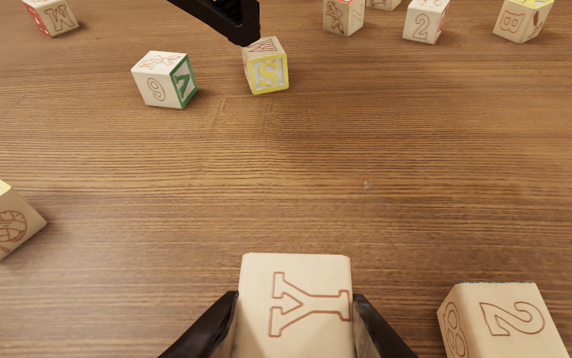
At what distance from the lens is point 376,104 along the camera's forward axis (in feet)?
0.840

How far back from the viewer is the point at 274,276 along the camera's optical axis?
8.9 cm

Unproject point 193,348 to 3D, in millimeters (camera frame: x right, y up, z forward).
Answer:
(-17, -31, 63)

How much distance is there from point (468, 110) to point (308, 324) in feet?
0.731

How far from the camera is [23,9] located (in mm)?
428

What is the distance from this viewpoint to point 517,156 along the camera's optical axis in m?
0.208

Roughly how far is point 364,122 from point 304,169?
63mm

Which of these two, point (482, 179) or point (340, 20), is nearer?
point (482, 179)

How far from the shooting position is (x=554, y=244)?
0.164 metres

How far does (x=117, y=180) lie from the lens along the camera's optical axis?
218 millimetres

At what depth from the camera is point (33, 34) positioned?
0.377m

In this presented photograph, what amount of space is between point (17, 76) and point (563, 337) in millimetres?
423

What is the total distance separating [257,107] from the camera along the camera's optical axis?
0.262 meters

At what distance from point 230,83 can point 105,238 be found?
0.158 metres

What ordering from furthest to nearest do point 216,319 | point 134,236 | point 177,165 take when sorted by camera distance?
point 177,165 > point 134,236 > point 216,319

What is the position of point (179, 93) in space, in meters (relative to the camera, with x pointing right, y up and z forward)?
(-0.078, 0.063, 0.262)
